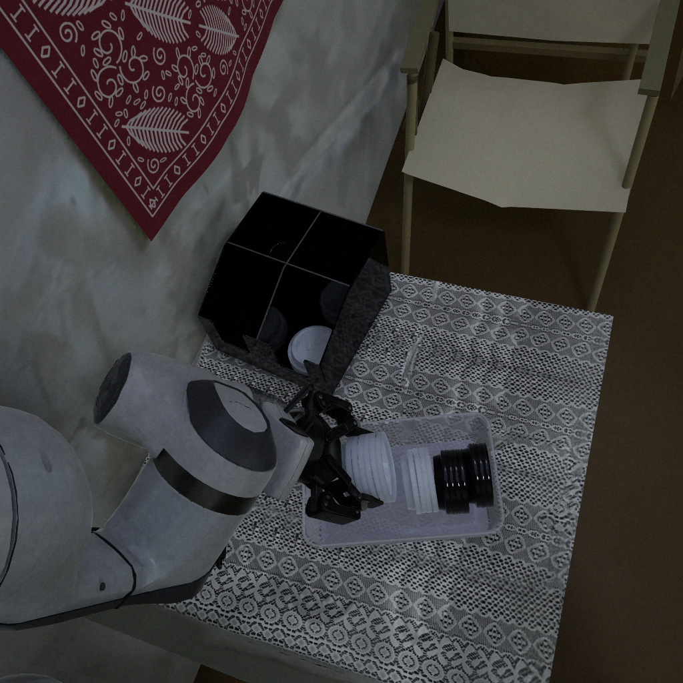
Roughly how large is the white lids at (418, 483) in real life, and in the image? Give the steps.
Physical size: about 8.1 cm
Edge pixels: (412, 448), (423, 512)
Size in pixels = sqrt((423 - 412)^2 + (512 - 448)^2) = 65 px
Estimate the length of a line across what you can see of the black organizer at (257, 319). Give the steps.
Physical size: about 25.1 cm
Edge pixels: (263, 370), (331, 213)
Size in pixels = sqrt((331 - 263)^2 + (370 - 213)^2) = 171 px
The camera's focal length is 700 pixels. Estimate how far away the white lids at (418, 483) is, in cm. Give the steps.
Depth = focal length * physical size / size in pixels = 700 * 8.1 / 65 = 87.2 cm
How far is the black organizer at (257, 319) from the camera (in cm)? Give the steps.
Depth = focal length * physical size / size in pixels = 700 * 25.1 / 171 = 102.7 cm
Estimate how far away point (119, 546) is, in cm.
55.1
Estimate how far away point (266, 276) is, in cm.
103.6
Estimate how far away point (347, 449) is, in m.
0.80
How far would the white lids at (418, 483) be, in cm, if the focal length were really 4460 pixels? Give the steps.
Depth = focal length * physical size / size in pixels = 4460 * 8.1 / 65 = 555.8 cm
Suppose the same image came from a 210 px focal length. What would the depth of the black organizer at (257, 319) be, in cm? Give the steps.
Depth = focal length * physical size / size in pixels = 210 * 25.1 / 171 = 30.8 cm
